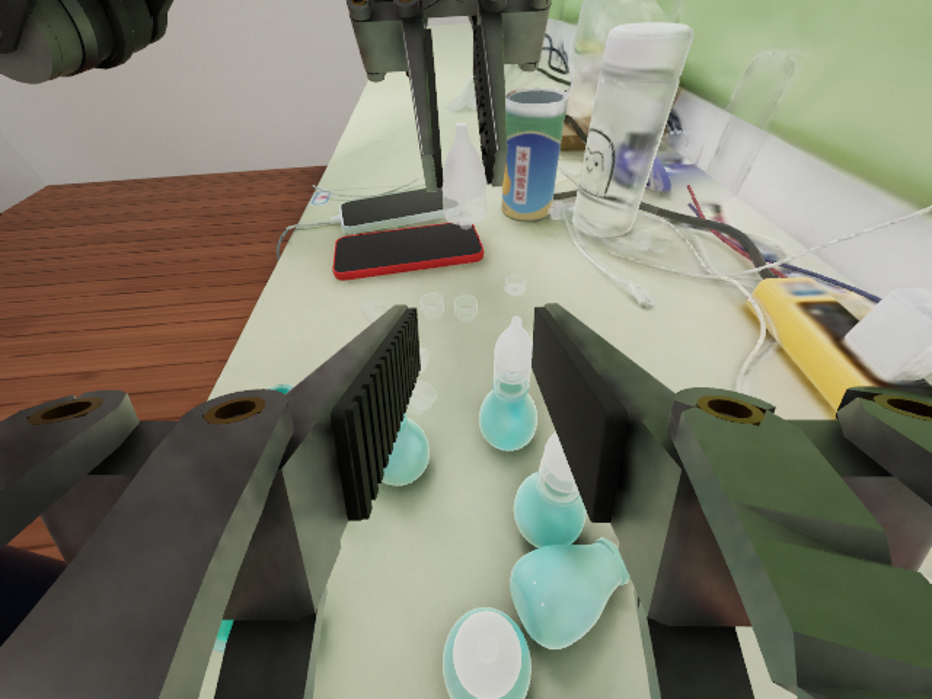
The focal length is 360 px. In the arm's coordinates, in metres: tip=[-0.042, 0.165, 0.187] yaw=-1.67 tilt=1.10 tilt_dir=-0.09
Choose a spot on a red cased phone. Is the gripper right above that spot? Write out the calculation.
Red cased phone: pixel (407, 257)
Going straight down, the gripper lands at: (480, 499)
Error right in the image ~ -0.073 m
Error up in the image ~ 0.244 m
Image right, in the arm's axes = (cos(yaw), sin(yaw)) = (cos(-1.67), sin(-1.67)) = (-0.099, -0.995)
Image up, in the arm's axes = (-sin(yaw), cos(yaw)) = (0.995, -0.099)
Move = error right * image right + error up * image up = -0.073 * (-0.099, -0.995) + 0.244 * (0.995, -0.099) = (0.250, 0.048) m
New position = tip + move = (-0.042, 0.165) + (0.250, 0.048) = (0.208, 0.213) m
Distance to move = sqrt(0.250**2 + 0.048**2) = 0.255 m
Lined up (within 0.02 m)? 0.255 >= 0.02, so no
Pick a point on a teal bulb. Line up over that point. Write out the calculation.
Teal bulb: pixel (516, 428)
Going straight down, the gripper lands at: (480, 499)
Error right in the image ~ 0.021 m
Error up in the image ~ 0.030 m
Image right, in the arm's axes = (cos(yaw), sin(yaw)) = (cos(-1.67), sin(-1.67)) = (-0.099, -0.995)
Image up, in the arm's axes = (-sin(yaw), cos(yaw)) = (0.995, -0.099)
Move = error right * image right + error up * image up = 0.021 * (-0.099, -0.995) + 0.030 * (0.995, -0.099) = (0.028, -0.024) m
New position = tip + move = (-0.042, 0.165) + (0.028, -0.024) = (-0.014, 0.141) m
Distance to move = sqrt(0.028**2 + (-0.024)**2) = 0.037 m
Lined up already (within 0.02 m)? 0.037 >= 0.02, so no
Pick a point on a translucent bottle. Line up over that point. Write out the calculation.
Translucent bottle: pixel (628, 131)
Going straight down, the gripper lands at: (480, 499)
Error right in the image ~ 0.137 m
Error up in the image ~ 0.283 m
Image right, in the arm's axes = (cos(yaw), sin(yaw)) = (cos(-1.67), sin(-1.67)) = (-0.099, -0.995)
Image up, in the arm's axes = (-sin(yaw), cos(yaw)) = (0.995, -0.099)
Move = error right * image right + error up * image up = 0.137 * (-0.099, -0.995) + 0.283 * (0.995, -0.099) = (0.268, -0.164) m
New position = tip + move = (-0.042, 0.165) + (0.268, -0.164) = (0.226, 0.001) m
Distance to move = sqrt(0.268**2 + (-0.164)**2) = 0.314 m
Lined up already (within 0.02 m)? 0.314 >= 0.02, so no
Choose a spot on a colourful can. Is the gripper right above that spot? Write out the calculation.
Colourful can: pixel (527, 156)
Going straight down, the gripper lands at: (480, 499)
Error right in the image ~ 0.055 m
Error up in the image ~ 0.326 m
Image right, in the arm's axes = (cos(yaw), sin(yaw)) = (cos(-1.67), sin(-1.67)) = (-0.099, -0.995)
Image up, in the arm's axes = (-sin(yaw), cos(yaw)) = (0.995, -0.099)
Move = error right * image right + error up * image up = 0.055 * (-0.099, -0.995) + 0.326 * (0.995, -0.099) = (0.319, -0.087) m
New position = tip + move = (-0.042, 0.165) + (0.319, -0.087) = (0.277, 0.078) m
Distance to move = sqrt(0.319**2 + (-0.087)**2) = 0.331 m
Lined up (within 0.02 m)? 0.331 >= 0.02, so no
